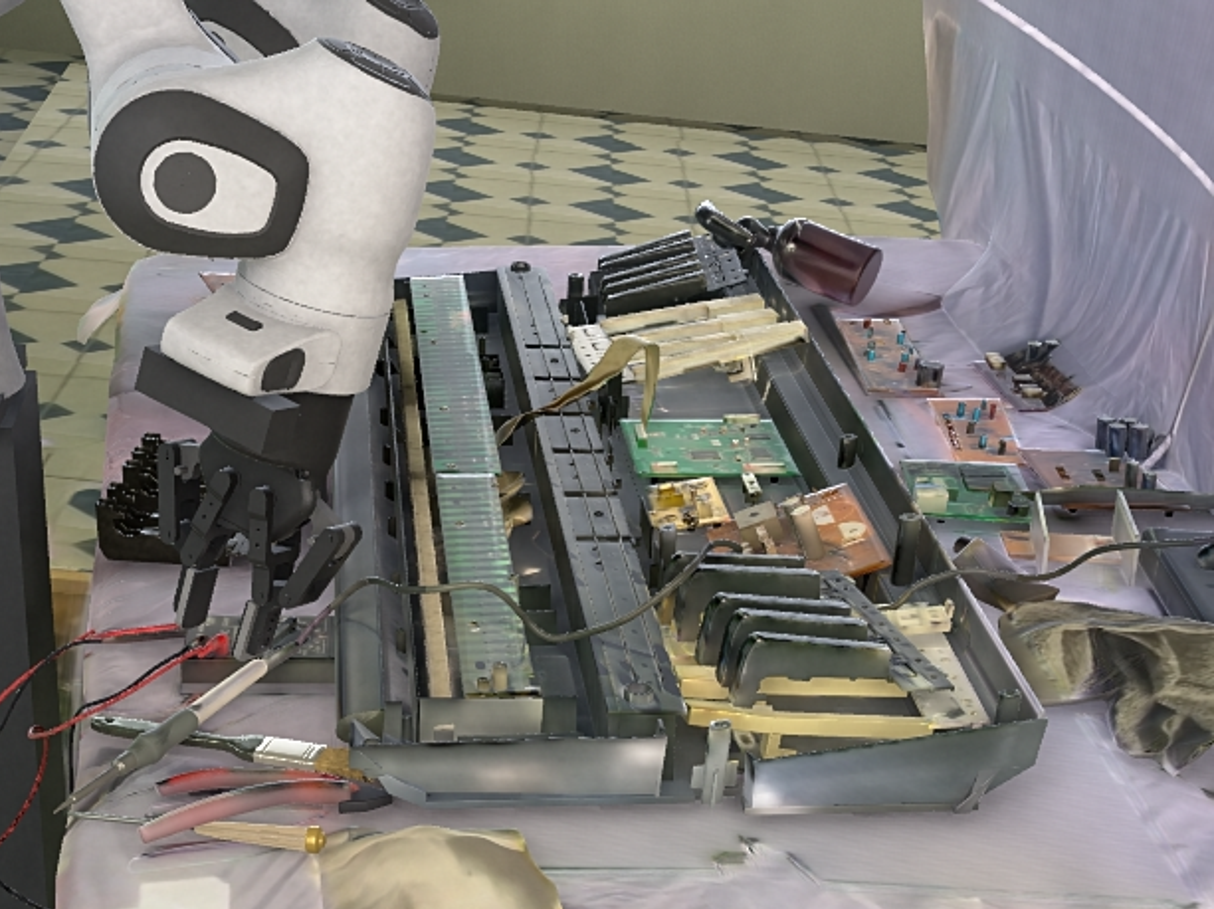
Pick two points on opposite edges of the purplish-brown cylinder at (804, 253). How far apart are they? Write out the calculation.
Actual span: about 18.0 cm
Edge pixels: (695, 210), (874, 282)
Span in pixels = sqrt((874 - 695)^2 + (282 - 210)^2) = 193 px
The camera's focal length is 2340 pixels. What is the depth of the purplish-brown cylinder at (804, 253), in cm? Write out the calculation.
Distance from the camera = focal length * actual span / span in pixels = 2340 * 18.0 / 193 = 218.2 cm
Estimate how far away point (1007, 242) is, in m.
2.180
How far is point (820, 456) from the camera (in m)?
1.708
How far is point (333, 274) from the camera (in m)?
1.248
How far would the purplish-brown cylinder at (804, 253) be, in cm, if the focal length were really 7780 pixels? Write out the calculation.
Distance from the camera = focal length * actual span / span in pixels = 7780 * 18.0 / 193 = 725.6 cm
